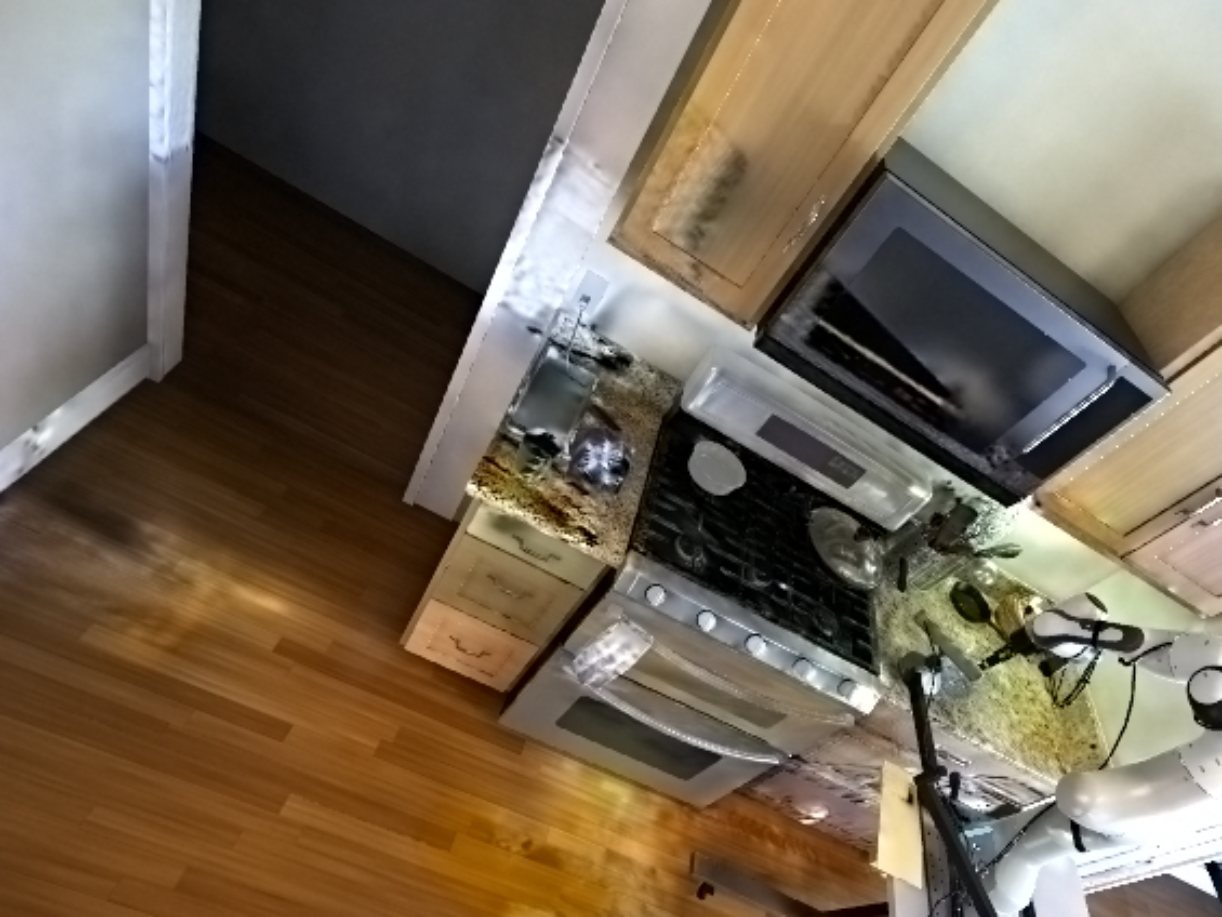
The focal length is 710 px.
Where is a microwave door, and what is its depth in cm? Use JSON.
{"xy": [922, 349], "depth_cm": 146.3}
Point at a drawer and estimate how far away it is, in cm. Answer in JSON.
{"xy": [520, 608], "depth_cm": 190.3}
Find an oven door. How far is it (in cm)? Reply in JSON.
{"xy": [809, 710], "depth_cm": 187.6}
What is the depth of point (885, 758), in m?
2.113
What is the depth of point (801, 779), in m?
2.282
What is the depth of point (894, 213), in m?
1.292
